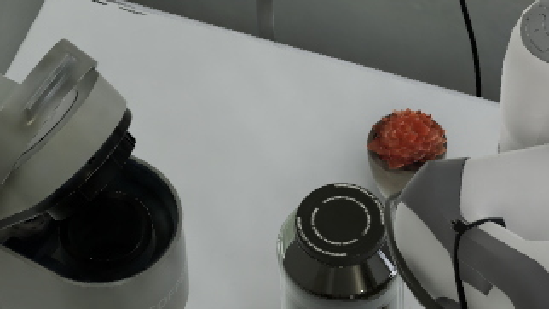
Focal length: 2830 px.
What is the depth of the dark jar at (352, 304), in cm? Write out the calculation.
True size ≈ 8.7 cm
Opposite edges: (281, 306), (403, 303)
Size in the image = √((403 - 281)² + (306 - 303)²) = 122 px
Depth = focal length · true size / size in the image = 2830 · 8.7 / 122 = 201.8 cm
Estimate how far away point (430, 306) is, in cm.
166.3
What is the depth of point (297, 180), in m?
2.21
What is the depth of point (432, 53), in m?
2.89
